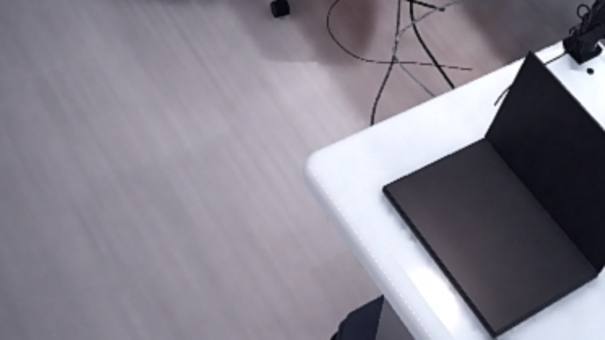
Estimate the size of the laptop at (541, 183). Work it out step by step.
Physical size ≈ 40.8 cm
Opposite edges: (444, 273), (603, 127)
Size in pixels = √((603 − 444)² + (273 − 127)²) = 216 px
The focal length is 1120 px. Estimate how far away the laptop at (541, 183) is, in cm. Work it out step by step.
Depth = focal length × physical size / size in pixels = 1120 × 40.8 / 216 = 211.6 cm
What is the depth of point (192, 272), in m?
2.862
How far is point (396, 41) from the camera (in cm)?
347.7
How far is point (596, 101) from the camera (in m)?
2.489
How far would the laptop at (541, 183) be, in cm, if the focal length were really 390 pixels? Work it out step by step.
Depth = focal length × physical size / size in pixels = 390 × 40.8 / 216 = 73.7 cm
